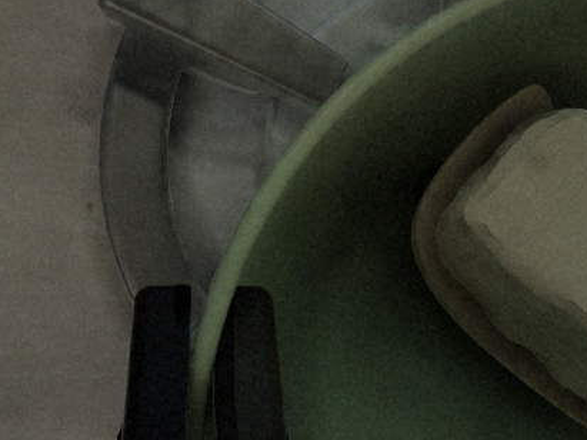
Prompt: Which of the two, point (500, 137) or point (32, 319), is further from the camera?
Response: point (32, 319)

Prompt: Which of the two, point (263, 190) or point (560, 162), is further from the camera?
Response: point (560, 162)

Prompt: Which of the two, point (486, 416) or point (116, 323), is further from the camera?
Response: point (116, 323)

Prompt: Is it more than 4.4 in from the camera to point (36, 105)? Return a boolean.
Response: true

